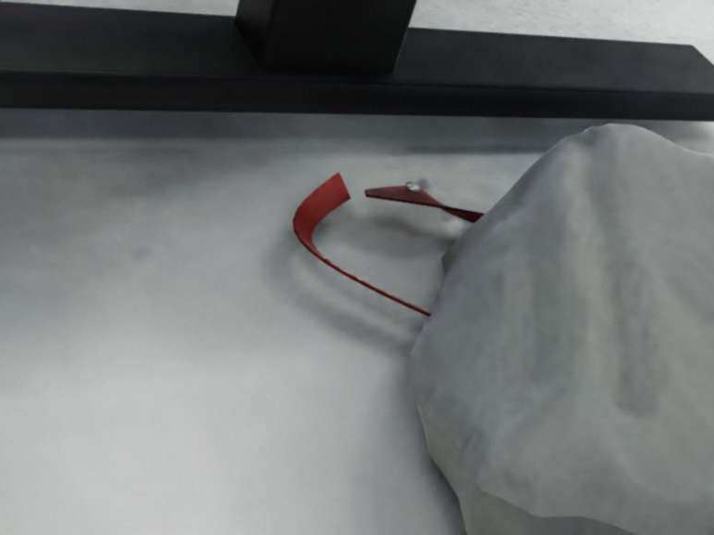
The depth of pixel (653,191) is fifty centimetres.
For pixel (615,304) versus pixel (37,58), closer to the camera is pixel (615,304).
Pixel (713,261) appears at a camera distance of forty-eight centimetres.
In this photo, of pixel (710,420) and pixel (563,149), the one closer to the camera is pixel (710,420).
